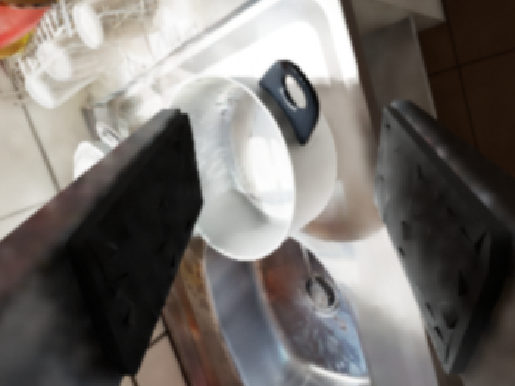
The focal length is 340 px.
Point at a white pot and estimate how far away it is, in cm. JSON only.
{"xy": [268, 133], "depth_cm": 48.6}
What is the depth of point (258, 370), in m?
0.75
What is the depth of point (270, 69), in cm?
33.4
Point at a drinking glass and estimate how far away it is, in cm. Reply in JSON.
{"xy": [94, 22], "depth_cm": 37.8}
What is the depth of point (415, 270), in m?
0.06
